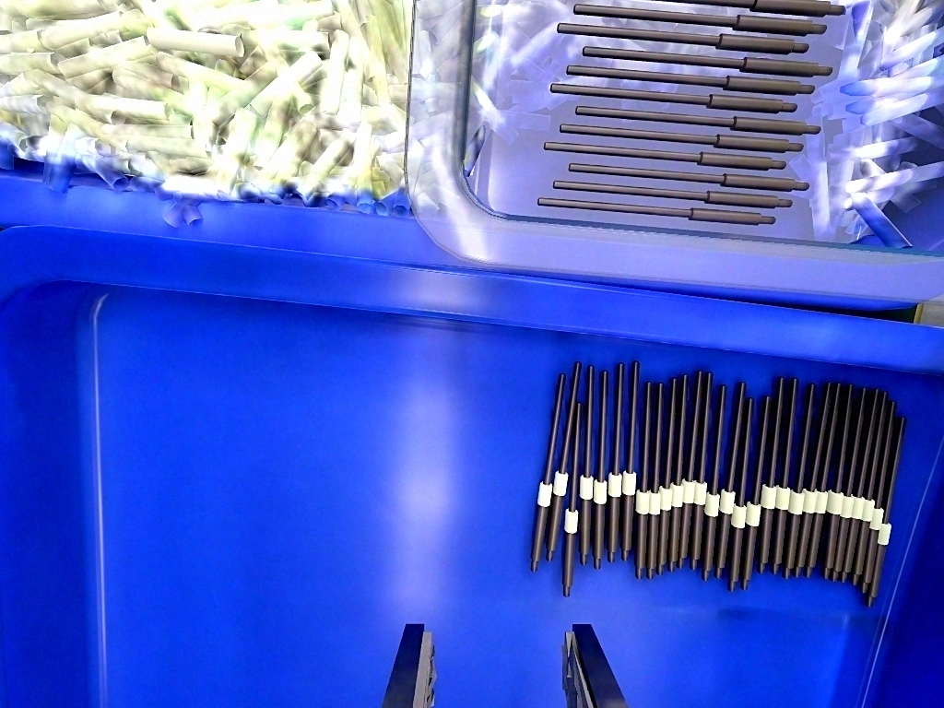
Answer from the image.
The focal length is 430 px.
Does reaching the pin at 686,501 mean moving the hand left or right?
A) left
B) right
B)
Should the jaws be shifted right to match up with the metal pin at 743,197?
A) Yes
B) No
A)
What's the left-right separation from the fingertips to the bare pin at 754,20?
A) 92 mm left
B) 92 mm right
B)
The spot at 259,120: how do the jaws need to move on all three axes to get there?
A) 75 mm left, 141 mm down, 58 mm forward
B) 75 mm right, 141 mm up, 58 mm forward
C) 75 mm left, 141 mm up, 58 mm forward
D) 75 mm right, 141 mm down, 58 mm forward
C)
